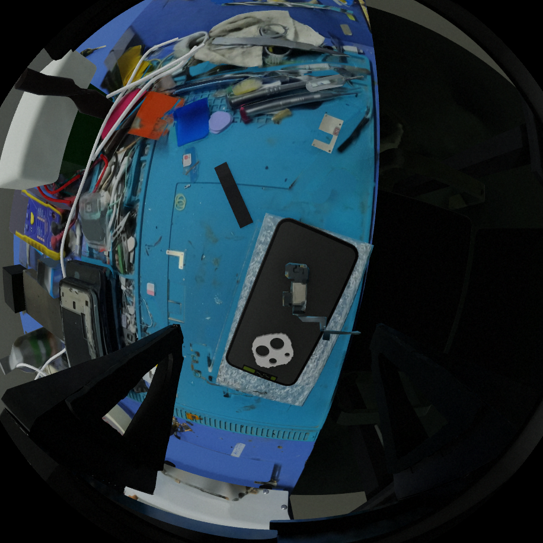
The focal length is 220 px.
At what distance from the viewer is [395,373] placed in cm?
7.6

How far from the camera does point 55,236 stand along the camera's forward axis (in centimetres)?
17.0

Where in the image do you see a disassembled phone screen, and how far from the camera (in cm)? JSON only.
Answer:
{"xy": [88, 346], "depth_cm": 16.7}

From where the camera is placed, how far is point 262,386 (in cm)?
19.6

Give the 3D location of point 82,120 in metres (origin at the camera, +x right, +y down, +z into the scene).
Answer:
(-0.217, -0.167, 0.138)

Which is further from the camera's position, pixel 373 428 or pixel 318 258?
pixel 373 428

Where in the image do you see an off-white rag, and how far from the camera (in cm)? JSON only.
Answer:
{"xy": [251, 29], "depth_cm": 12.1}

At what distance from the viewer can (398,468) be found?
0.160 ft

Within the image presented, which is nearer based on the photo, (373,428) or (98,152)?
(98,152)

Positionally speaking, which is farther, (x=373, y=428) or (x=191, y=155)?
(x=373, y=428)

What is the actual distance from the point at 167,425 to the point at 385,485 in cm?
55.1

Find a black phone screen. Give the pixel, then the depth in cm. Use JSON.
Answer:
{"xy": [261, 300], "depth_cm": 17.9}

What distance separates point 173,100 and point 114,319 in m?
0.229

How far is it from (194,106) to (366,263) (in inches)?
8.51

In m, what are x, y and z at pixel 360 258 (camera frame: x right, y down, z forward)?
(0.074, -0.011, 0.172)

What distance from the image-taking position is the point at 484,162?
27.4 centimetres

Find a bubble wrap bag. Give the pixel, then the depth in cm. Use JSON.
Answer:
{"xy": [322, 354], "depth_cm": 18.7}

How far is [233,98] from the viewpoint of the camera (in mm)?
148

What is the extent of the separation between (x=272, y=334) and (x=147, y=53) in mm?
347

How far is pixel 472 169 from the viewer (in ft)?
1.066

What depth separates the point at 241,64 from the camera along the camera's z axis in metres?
0.142
